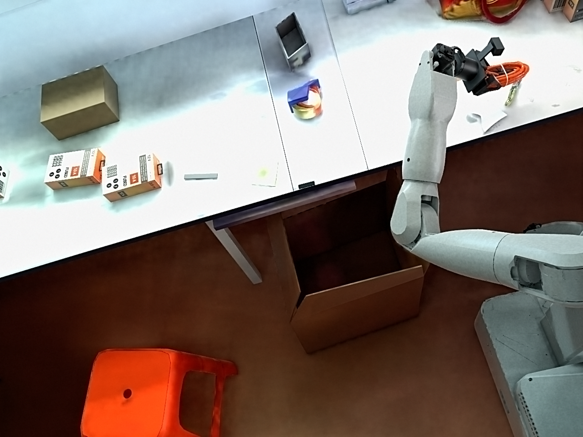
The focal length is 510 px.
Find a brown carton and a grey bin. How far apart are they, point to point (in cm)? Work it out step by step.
Brown carton: pixel (346, 287), depth ≈ 152.2 cm
Grey bin: pixel (300, 50), depth ≈ 164.1 cm
Gap across the image ≈ 76.1 cm
Depth gap = 164.1 - 152.2 = 11.9 cm
Total distance = √(gap across the image² + depth gap²) = √(76.1² + 11.9²) = 77.0 cm
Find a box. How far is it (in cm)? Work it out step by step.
Position in the image: (56, 175)
Edges: (46, 173), (104, 165)
Size in the image = √((104 - 46)² + (173 - 165)²) = 59 px
Actual size ≈ 18.3 cm
Distance = focal length × actual size / size in the image = 510 × 18.3 / 59 = 158.2 cm
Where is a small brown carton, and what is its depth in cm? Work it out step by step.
Position in the image: (93, 91)
Edges: (40, 115), (117, 90)
Size in the image = √((117 - 40)² + (115 - 90)²) = 81 px
Actual size ≈ 26.6 cm
Distance = focal length × actual size / size in the image = 510 × 26.6 / 81 = 167.5 cm
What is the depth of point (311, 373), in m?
1.97
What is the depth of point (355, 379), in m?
1.93
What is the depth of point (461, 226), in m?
2.12
